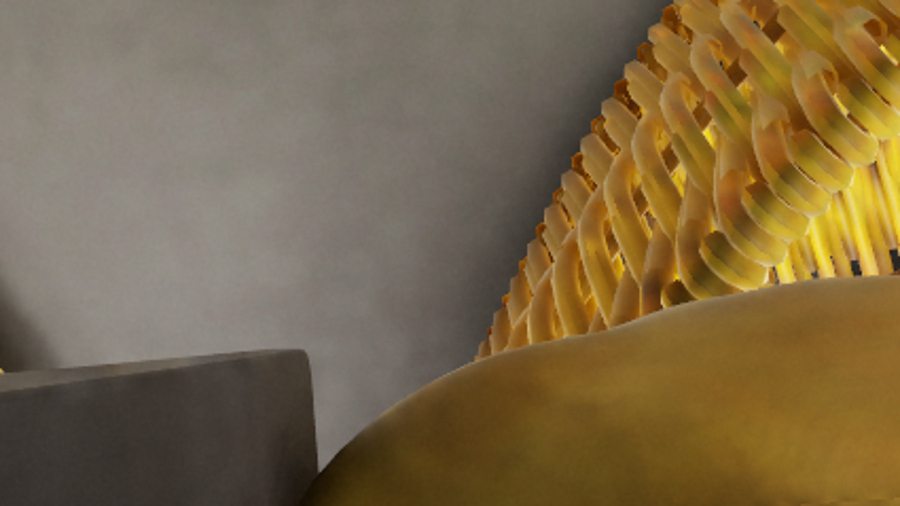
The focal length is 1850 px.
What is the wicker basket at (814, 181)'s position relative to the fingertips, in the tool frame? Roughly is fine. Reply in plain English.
1 cm to the right, 1 cm up and 3 cm forward in the gripper frame.
